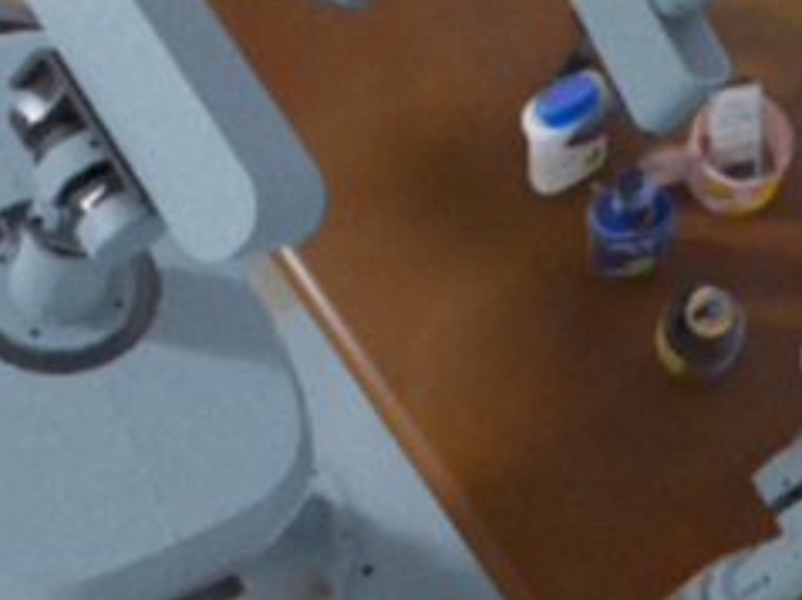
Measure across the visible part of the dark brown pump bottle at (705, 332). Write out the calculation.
Real size ≈ 7.7 cm
Endpoints: (657, 332), (743, 332)
Size in the image = 743 − 657 = 86 px
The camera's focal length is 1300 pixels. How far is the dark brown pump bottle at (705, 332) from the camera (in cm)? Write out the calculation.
Depth = focal length × real size ÷ size in the image = 1300 × 7.7 ÷ 86 = 116.4 cm
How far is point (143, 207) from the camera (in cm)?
50.9
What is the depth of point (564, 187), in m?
1.31
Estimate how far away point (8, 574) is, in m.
0.54
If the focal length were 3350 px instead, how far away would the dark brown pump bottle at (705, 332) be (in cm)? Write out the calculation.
Depth = focal length × real size ÷ size in the image = 3350 × 7.7 ÷ 86 = 299.9 cm
